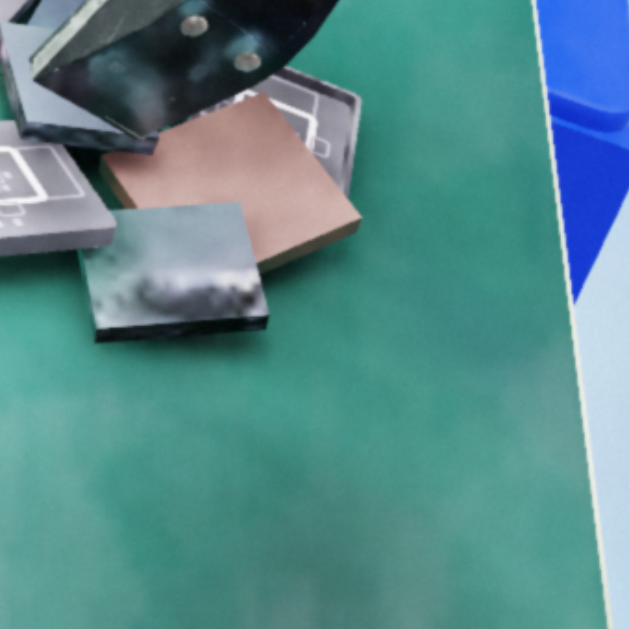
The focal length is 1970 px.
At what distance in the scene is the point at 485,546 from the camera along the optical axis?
0.369m

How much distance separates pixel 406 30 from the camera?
0.469m

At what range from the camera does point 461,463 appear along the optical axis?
0.380 m

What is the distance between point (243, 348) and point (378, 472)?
3.5 cm

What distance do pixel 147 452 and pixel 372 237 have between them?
86 mm

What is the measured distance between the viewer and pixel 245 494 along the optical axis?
13.89 inches

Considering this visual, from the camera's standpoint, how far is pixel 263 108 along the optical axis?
1.322 ft

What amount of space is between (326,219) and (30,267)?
61 mm

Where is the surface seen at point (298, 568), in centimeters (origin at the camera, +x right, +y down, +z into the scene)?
(-0.3, 4.4, 34.7)

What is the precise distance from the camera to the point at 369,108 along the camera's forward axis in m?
0.443

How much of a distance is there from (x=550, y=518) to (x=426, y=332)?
1.83 inches

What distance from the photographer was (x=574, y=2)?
1.154 meters

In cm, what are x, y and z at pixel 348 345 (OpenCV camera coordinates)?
(0.7, 0.6, 38.9)

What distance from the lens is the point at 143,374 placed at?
0.362 metres

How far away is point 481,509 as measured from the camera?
1.229 feet

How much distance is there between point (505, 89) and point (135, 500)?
17.1cm

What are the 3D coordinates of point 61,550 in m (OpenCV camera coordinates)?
(-0.042, 0.039, 0.328)
